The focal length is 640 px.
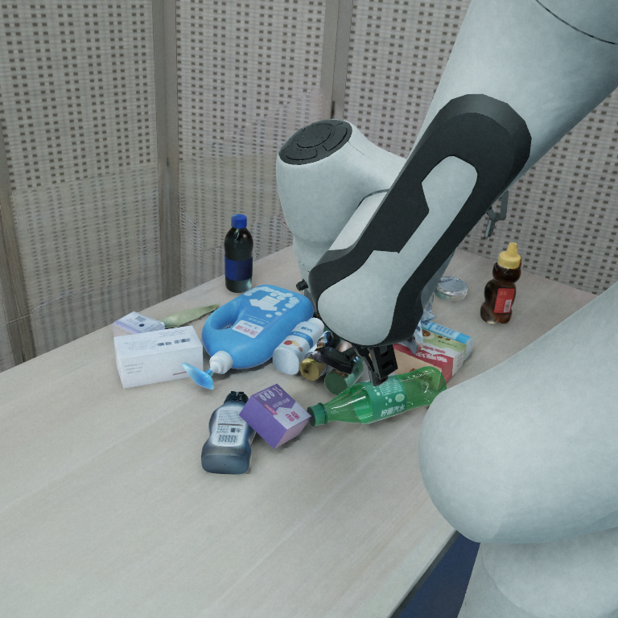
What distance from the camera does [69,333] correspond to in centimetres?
189.3

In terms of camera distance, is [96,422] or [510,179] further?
[96,422]

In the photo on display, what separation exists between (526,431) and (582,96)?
192 millimetres

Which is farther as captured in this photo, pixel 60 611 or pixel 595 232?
pixel 595 232

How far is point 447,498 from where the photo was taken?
0.38 meters

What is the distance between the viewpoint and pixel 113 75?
165.0 centimetres

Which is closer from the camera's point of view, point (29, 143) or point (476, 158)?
point (476, 158)

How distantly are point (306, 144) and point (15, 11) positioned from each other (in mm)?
1235

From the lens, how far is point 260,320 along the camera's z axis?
1.06 metres

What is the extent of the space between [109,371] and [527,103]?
2.686 ft

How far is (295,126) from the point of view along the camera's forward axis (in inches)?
68.20

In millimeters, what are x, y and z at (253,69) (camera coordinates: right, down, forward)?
(-147, -631, 1679)

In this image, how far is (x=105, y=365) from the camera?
102.9cm

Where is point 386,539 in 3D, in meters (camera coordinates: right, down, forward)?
(0.093, 0.276, 0.763)

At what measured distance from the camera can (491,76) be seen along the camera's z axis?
1.195 ft

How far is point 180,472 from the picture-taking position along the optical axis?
836 mm

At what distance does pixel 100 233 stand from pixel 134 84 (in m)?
0.42
